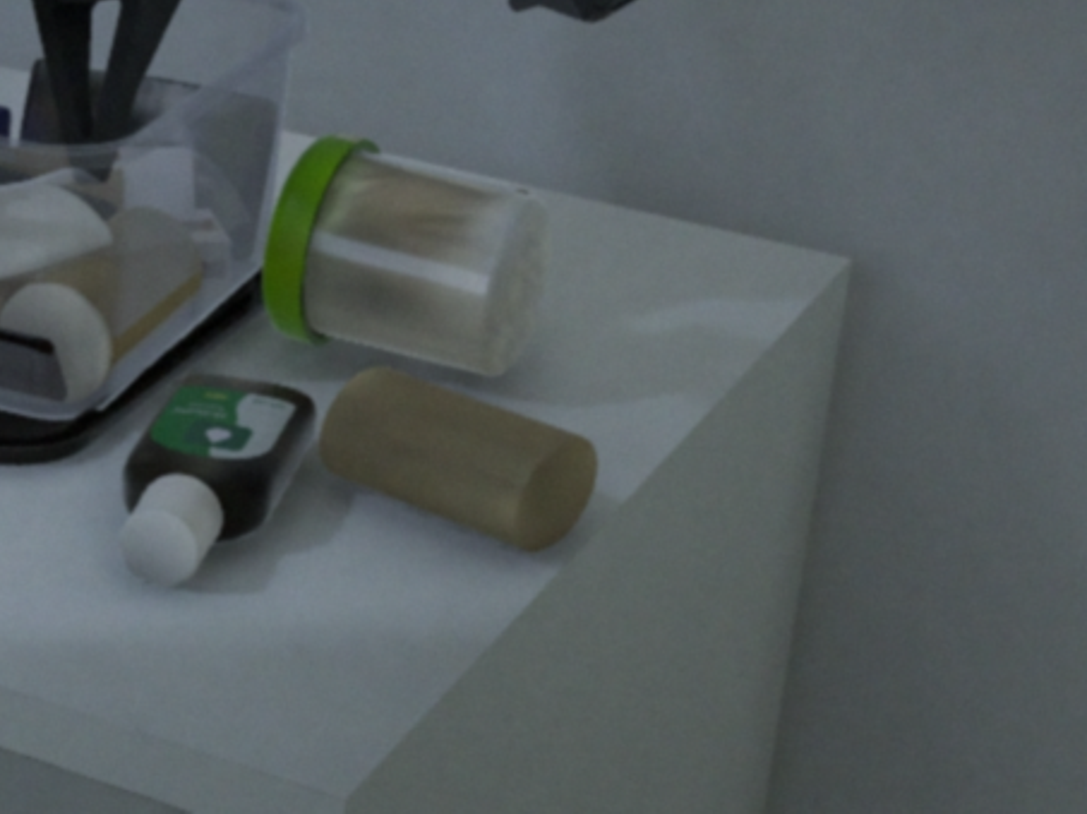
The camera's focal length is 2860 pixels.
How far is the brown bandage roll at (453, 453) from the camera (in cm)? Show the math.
Physical span ≈ 8.0 cm
Edges: (331, 405), (585, 506)
Span in pixels = √((585 - 331)² + (506 - 405)²) = 273 px
Distance from the camera = focal length · physical span / span in pixels = 2860 · 8.0 / 273 = 83.8 cm
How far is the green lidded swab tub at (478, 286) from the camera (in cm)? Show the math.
Physical span ≈ 6.1 cm
Edges: (405, 355), (450, 173)
Span in pixels = √((450 - 405)² + (355 - 173)²) = 187 px
Distance from the camera = focal length · physical span / span in pixels = 2860 · 6.1 / 187 = 93.3 cm
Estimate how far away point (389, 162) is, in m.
0.94
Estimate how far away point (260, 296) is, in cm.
98.8
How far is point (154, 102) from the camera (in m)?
1.01
